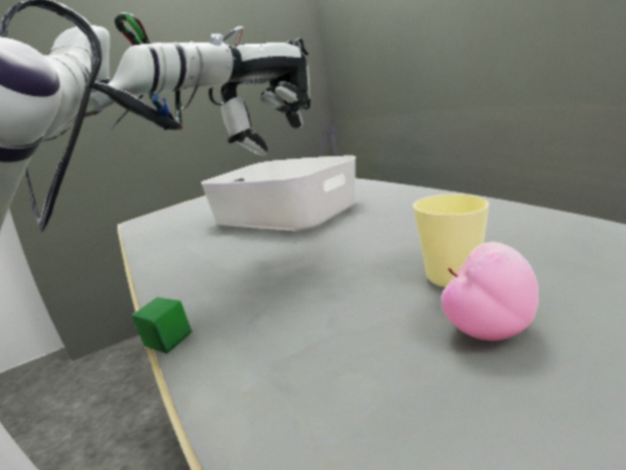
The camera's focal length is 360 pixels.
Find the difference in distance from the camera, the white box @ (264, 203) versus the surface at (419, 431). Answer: approx. 422 mm
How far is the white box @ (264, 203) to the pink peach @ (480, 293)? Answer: approx. 441 mm
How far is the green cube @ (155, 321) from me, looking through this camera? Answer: approx. 312 mm
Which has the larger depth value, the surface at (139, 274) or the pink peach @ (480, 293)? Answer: the surface at (139, 274)
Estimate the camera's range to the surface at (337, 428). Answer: approx. 212 mm
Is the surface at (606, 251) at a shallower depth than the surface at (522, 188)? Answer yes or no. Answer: yes
